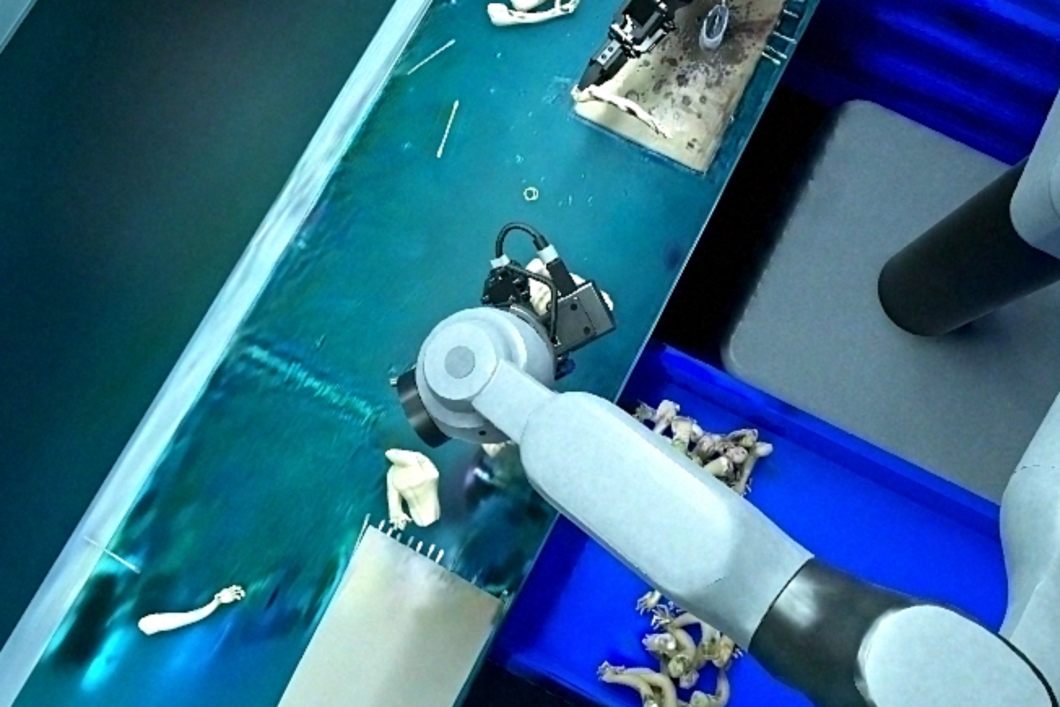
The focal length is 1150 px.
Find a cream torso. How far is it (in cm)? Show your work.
Position in the image: (421, 499)
Endpoints: (411, 451), (414, 521)
Size in the image = √((414 - 411)² + (521 - 451)²) = 70 px
Actual size ≈ 7.2 cm
Distance = focal length × actual size / size in the image = 1150 × 7.2 / 70 = 118.3 cm
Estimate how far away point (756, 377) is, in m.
1.613
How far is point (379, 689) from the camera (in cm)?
111.4
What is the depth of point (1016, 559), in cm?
67.6
